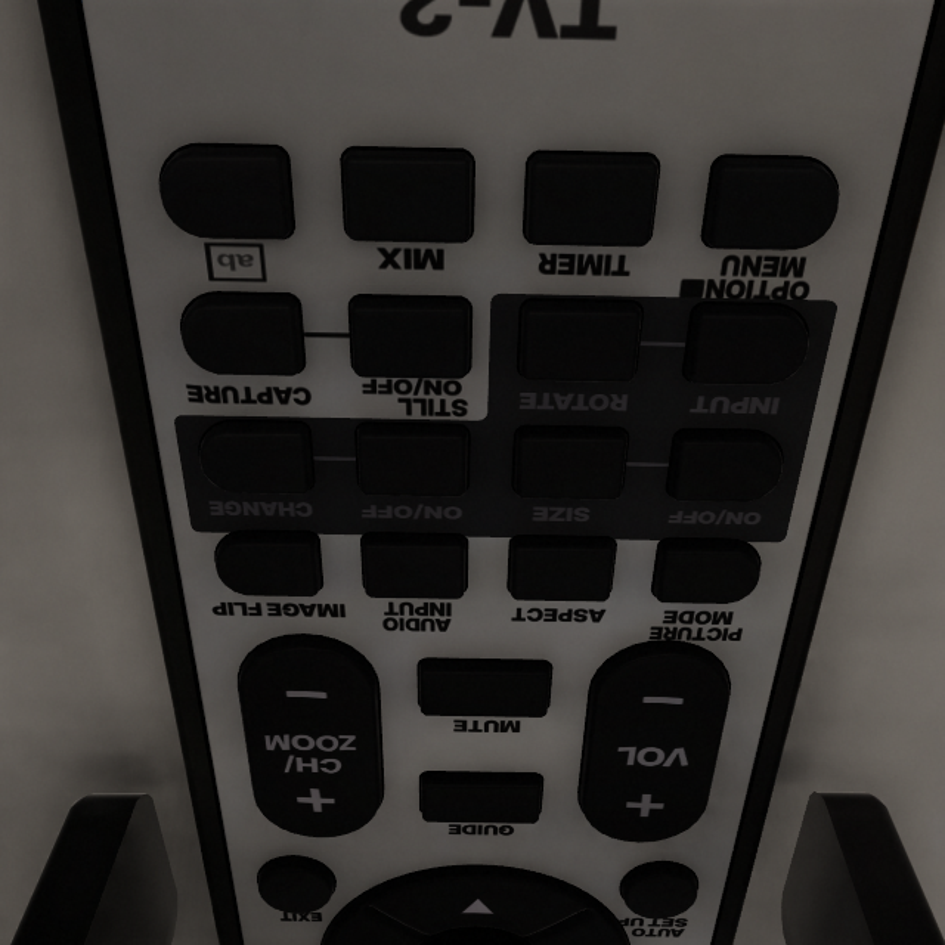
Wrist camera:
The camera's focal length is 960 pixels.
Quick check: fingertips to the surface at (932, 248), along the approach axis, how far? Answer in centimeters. 0.5
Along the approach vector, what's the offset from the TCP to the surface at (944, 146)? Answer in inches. 0.2
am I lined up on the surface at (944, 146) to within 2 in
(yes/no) No.
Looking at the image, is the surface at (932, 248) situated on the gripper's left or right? right
